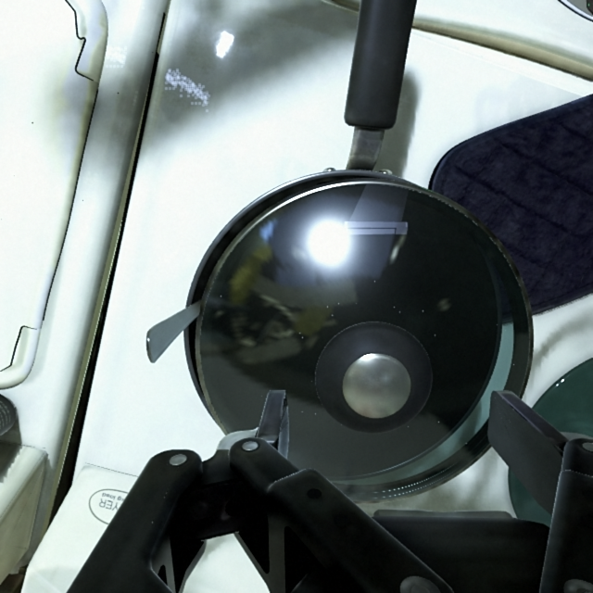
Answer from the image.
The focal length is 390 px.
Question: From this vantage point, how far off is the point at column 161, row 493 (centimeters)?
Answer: 8.9 centimeters

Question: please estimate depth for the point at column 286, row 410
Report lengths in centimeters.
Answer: 13.5 centimeters

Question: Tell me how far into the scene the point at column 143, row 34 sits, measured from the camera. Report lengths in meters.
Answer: 0.297 meters

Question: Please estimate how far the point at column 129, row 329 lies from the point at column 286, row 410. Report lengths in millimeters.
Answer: 249 millimeters

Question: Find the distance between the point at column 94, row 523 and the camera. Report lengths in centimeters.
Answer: 33.1 centimeters

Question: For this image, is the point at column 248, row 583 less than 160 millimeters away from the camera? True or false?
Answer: false

